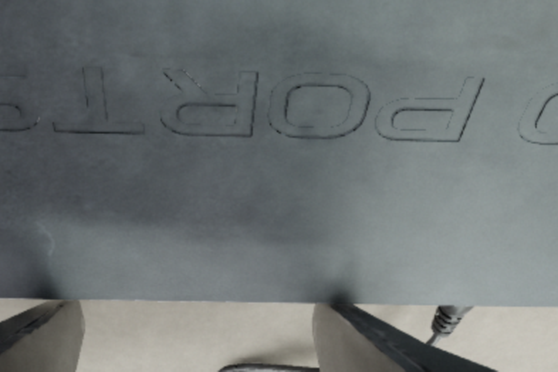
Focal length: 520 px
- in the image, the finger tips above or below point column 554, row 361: Above
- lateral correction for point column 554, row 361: Right: 11.9 cm
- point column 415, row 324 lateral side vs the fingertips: Right
